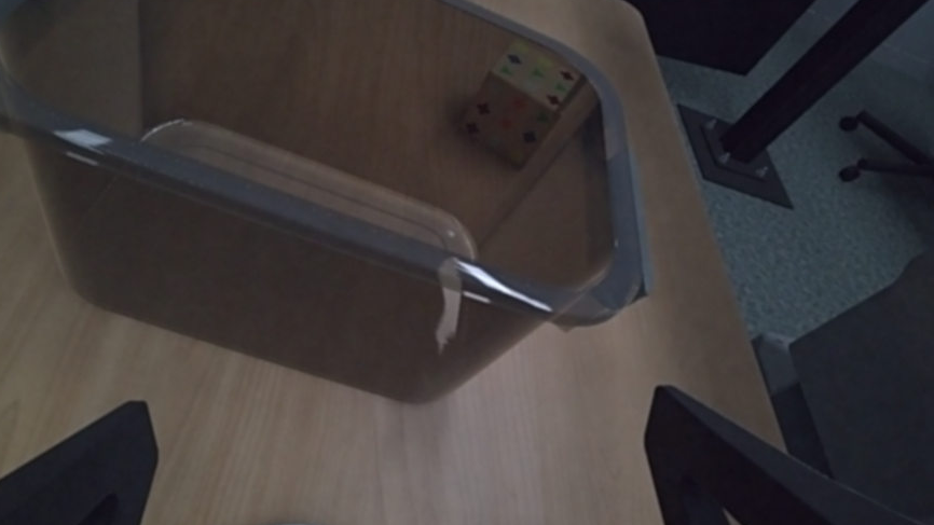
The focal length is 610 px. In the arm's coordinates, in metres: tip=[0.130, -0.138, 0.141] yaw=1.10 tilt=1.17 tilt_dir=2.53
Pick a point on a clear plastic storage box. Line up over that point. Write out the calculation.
Clear plastic storage box: at (348, 231)
Spot straight below the gripper: below the image
Error right in the image ~ -0.003 m
Error up in the image ~ 0.072 m
Image right, in the arm's axes = (cos(yaw), sin(yaw)) = (cos(1.10), sin(1.10)) = (0.454, 0.891)
Image up, in the arm's axes = (-sin(yaw), cos(yaw)) = (-0.891, 0.454)
Move = error right * image right + error up * image up = -0.003 * (0.454, 0.891) + 0.072 * (-0.891, 0.454) = (-0.066, 0.030) m
Target = tip + move = (0.130, -0.138) + (-0.066, 0.030) = (0.064, -0.108) m
Length of the move = sqrt((-0.066)**2 + 0.030**2) = 0.072 m
Lined up already (within 0.02 m)? 0.072 >= 0.02, so no
